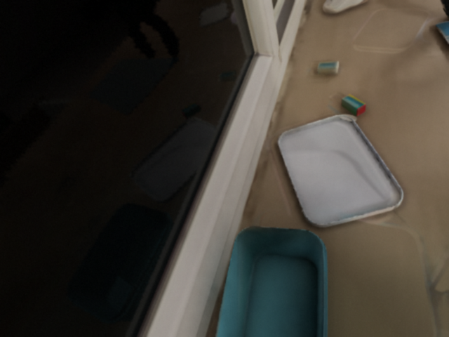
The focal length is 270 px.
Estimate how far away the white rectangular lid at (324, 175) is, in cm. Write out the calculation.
Actual span ~ 12.4 cm
Opposite edges: (292, 187), (379, 156)
Apparent span = sqrt((379 - 292)**2 + (187 - 156)**2) = 92 px
Distance from the camera = focal length * actual span / apparent span = 270 * 12.4 / 92 = 36.4 cm
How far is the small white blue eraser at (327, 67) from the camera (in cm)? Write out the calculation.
Actual span ~ 3.5 cm
Opposite edges: (317, 67), (337, 67)
Apparent span = 337 - 317 = 20 px
Distance from the camera = focal length * actual span / apparent span = 270 * 3.5 / 20 = 47.2 cm
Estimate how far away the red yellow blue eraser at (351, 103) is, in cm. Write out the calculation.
Actual span ~ 4.1 cm
Opposite edges: (342, 98), (364, 112)
Apparent span = sqrt((364 - 342)**2 + (112 - 98)**2) = 26 px
Distance from the camera = focal length * actual span / apparent span = 270 * 4.1 / 26 = 42.6 cm
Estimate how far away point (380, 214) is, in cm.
32.2
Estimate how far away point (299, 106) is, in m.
0.479
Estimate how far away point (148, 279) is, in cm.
23.3
